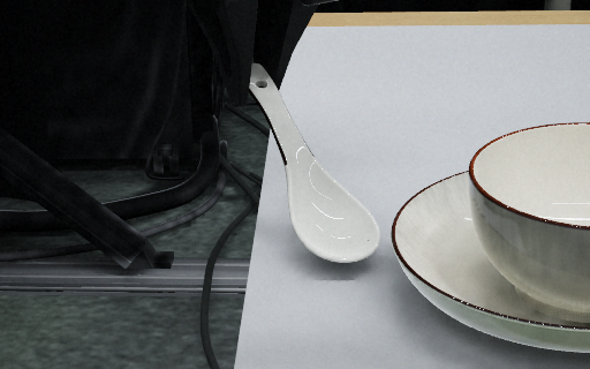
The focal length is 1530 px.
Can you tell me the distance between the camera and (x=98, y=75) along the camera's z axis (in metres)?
2.381

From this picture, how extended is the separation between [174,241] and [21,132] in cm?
30.2

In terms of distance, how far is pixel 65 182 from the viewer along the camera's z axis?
6.666ft

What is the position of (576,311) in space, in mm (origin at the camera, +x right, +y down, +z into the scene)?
(128, 58, 692)

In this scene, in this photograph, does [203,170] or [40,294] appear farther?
[203,170]

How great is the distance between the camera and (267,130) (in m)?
2.575

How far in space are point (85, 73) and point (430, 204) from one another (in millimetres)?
1657

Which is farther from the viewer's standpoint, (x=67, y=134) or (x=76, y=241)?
(x=67, y=134)

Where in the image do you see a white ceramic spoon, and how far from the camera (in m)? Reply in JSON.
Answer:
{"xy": [331, 227], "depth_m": 0.787}

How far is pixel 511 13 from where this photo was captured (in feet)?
4.023

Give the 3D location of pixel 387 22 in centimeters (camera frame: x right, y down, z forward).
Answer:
(7.4, -12.9, 121.2)

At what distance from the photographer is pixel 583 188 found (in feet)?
2.483

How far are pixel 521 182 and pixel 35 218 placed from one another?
61.06 inches

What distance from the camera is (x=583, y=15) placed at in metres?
1.216

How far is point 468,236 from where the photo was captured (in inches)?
30.62

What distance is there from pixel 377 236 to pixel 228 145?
1.784 metres

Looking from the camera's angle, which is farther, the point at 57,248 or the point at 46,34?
the point at 46,34

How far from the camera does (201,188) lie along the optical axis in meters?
2.339
